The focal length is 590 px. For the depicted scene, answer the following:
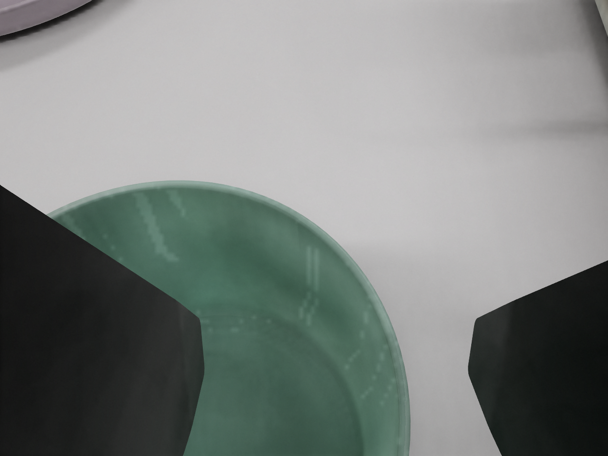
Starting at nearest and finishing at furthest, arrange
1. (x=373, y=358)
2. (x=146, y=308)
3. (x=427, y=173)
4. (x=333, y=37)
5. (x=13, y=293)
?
(x=13, y=293), (x=146, y=308), (x=373, y=358), (x=427, y=173), (x=333, y=37)

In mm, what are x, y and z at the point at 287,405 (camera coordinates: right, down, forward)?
(-6, 64, 211)

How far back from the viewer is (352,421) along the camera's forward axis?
20.4cm

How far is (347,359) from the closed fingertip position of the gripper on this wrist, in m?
0.095

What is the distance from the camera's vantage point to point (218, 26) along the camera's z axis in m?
0.315

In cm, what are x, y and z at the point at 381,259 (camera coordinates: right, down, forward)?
(3.2, 1.3, 24.0)

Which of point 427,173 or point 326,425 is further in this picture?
point 427,173

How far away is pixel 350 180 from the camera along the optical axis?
26.1 cm

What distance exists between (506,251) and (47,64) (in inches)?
9.78

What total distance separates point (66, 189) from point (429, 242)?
16.5cm

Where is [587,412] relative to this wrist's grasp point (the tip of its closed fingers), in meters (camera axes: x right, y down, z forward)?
(0.025, 0.000, -0.040)

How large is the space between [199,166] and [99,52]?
3.88 inches

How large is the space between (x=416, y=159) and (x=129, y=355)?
8.50 inches

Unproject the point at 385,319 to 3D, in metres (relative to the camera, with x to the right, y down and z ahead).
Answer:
(0.020, 0.022, 0.141)

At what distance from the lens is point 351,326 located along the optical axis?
6.84 inches

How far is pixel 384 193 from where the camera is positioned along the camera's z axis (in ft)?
0.840

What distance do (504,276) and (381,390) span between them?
98 mm

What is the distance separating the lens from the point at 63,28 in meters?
0.324

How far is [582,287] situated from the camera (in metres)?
0.064

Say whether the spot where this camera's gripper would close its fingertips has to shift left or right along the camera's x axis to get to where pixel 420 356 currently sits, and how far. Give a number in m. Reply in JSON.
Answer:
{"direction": "right", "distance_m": 0.038}

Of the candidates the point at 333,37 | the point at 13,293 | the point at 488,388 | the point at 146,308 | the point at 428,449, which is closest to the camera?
the point at 13,293

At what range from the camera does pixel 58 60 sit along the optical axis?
0.312 m

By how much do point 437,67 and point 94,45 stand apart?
181mm

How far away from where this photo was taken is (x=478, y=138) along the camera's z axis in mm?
267

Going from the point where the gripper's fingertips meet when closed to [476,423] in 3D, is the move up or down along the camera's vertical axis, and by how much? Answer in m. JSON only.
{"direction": "down", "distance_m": 0.049}

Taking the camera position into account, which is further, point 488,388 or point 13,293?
point 488,388

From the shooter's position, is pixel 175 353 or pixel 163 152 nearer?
pixel 175 353
